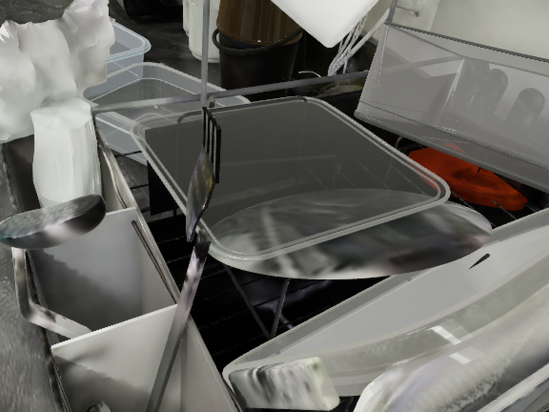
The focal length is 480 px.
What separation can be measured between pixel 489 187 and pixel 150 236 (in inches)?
14.31

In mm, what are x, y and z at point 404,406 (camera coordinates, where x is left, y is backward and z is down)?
(-53, -195, 82)

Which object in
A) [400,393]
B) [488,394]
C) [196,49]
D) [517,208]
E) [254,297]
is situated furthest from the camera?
[196,49]

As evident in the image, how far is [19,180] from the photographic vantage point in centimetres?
33.2

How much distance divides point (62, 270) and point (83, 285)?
19 mm

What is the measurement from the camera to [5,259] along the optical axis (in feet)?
1.46

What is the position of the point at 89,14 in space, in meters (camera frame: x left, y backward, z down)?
(0.111, -0.294, -0.114)

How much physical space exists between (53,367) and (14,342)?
0.22 metres

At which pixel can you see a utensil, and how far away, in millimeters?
(91, 211), 162 millimeters

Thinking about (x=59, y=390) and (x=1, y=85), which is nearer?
(x=59, y=390)

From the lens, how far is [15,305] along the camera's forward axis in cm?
40.9

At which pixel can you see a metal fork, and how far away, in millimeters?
[188, 298], 215 millimeters

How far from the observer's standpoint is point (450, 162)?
1.674 feet

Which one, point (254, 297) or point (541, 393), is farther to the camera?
point (254, 297)

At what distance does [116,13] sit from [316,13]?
772 millimetres

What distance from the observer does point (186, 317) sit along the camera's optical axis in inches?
8.68

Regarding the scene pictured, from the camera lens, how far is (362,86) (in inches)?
22.79

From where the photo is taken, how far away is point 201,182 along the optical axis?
0.17m

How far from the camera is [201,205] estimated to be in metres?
0.17
